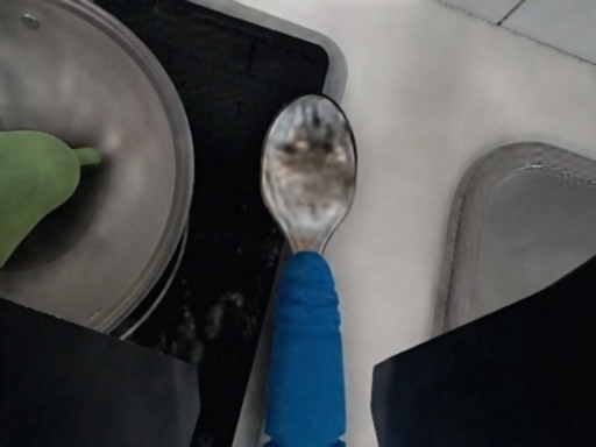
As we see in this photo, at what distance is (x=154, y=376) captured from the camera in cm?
6.4

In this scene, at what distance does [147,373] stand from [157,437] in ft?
0.041

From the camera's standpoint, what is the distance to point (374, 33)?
0.159 m

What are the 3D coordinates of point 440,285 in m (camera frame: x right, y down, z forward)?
(0.049, 0.021, 0.143)

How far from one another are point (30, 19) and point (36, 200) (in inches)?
1.82

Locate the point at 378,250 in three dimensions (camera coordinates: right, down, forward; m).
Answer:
(0.028, 0.009, 0.142)

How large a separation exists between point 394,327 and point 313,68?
0.093 m

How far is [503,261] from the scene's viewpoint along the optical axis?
226mm

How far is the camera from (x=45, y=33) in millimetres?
107

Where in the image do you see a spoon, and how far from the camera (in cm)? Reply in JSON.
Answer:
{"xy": [319, 139], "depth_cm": 13.4}

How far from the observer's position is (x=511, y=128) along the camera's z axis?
0.164 metres

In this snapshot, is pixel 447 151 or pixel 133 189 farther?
pixel 447 151

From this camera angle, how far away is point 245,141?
134 millimetres

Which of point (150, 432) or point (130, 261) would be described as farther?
point (130, 261)

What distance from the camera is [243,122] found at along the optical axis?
135 millimetres

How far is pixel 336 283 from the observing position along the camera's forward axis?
0.446ft

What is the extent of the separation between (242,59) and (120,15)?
0.041m

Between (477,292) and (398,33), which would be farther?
(477,292)
